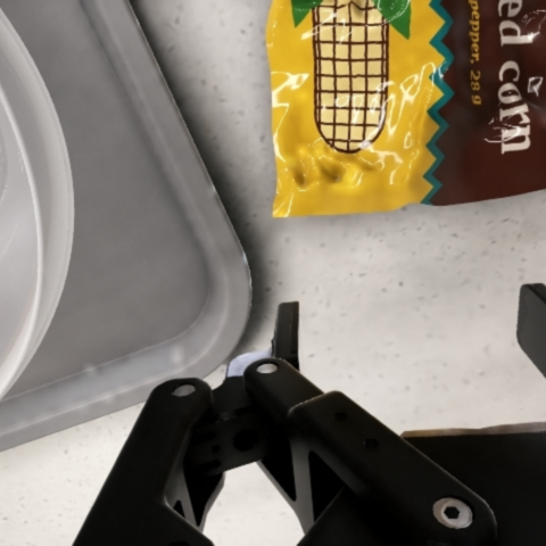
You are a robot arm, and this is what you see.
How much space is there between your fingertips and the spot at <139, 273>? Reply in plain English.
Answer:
Straight-line range from the fingertips to the spot at <139, 273>: 13.1 centimeters.
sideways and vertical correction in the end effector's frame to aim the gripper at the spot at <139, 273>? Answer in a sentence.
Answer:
The gripper should go 11.1 centimeters to the left and 1.4 centimeters down.
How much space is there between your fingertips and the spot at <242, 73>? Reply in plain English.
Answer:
Straight-line range from the fingertips to the spot at <242, 73>: 11.7 centimeters.
